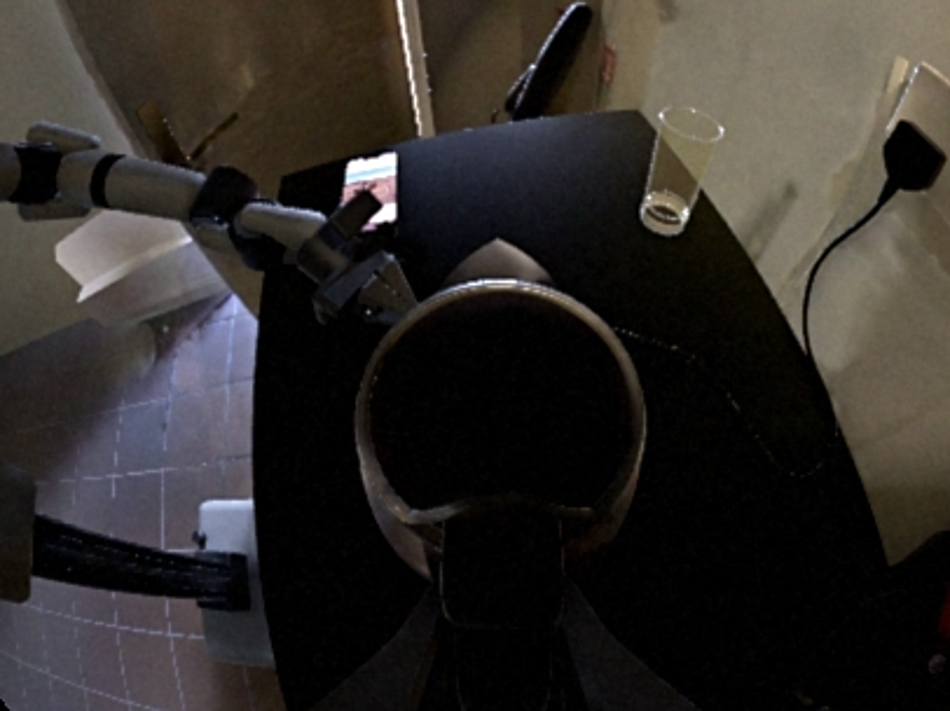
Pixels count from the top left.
Relative to where the gripper currently aims, the clear drinking glass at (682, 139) lies 174 mm to the right and 168 mm up.
To be level with the clear drinking glass, the gripper must still advance 317 mm.
